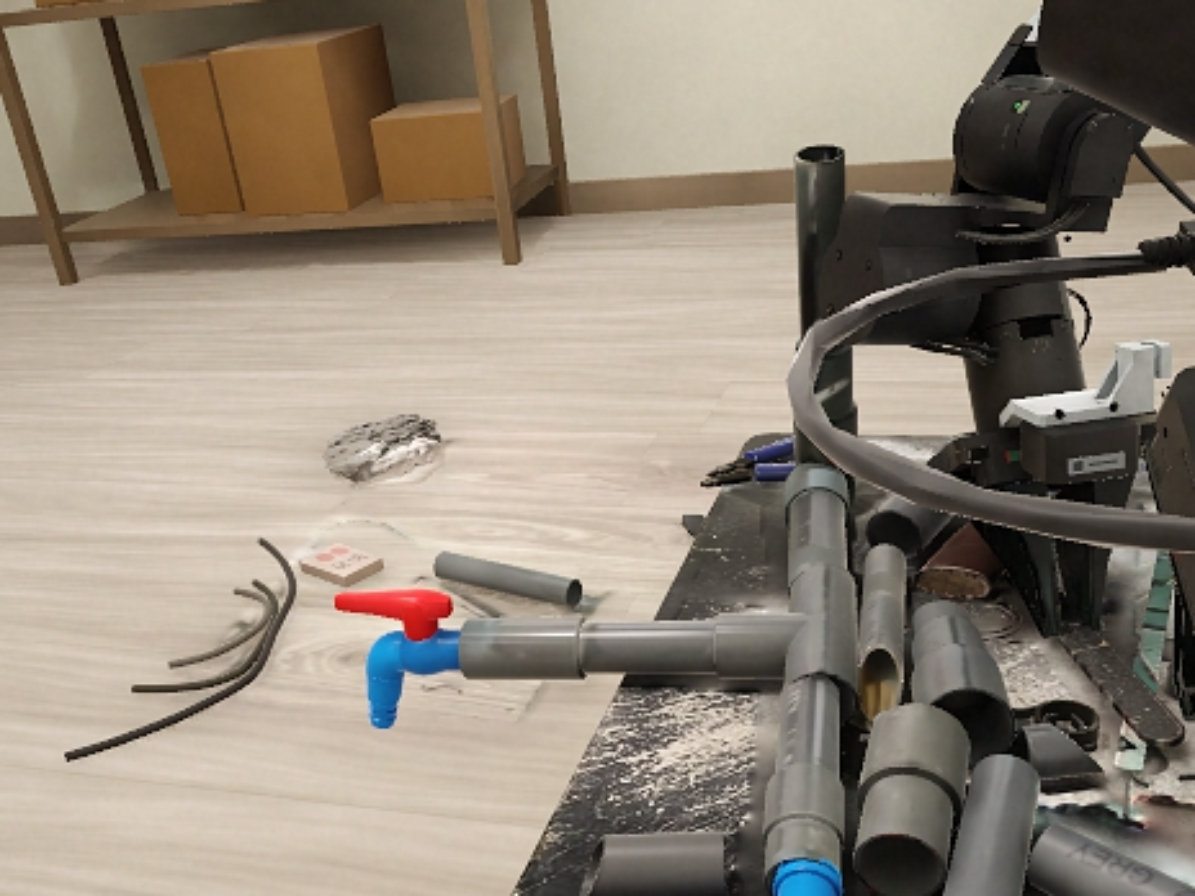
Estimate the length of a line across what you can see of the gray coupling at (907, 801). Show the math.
True span ~ 4.1 cm
Endpoints: (857, 795), (963, 808)
Span in pixels = sqrt((963 - 857)**2 + (808 - 795)**2) = 107 px
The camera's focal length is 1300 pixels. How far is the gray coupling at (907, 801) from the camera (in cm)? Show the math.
Distance from the camera = focal length * true span / span in pixels = 1300 * 4.1 / 107 = 49.8 cm
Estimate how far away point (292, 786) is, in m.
1.066
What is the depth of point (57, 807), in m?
1.075
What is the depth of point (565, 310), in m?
2.207
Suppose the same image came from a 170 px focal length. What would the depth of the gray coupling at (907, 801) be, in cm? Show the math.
Distance from the camera = focal length * true span / span in pixels = 170 * 4.1 / 107 = 6.5 cm
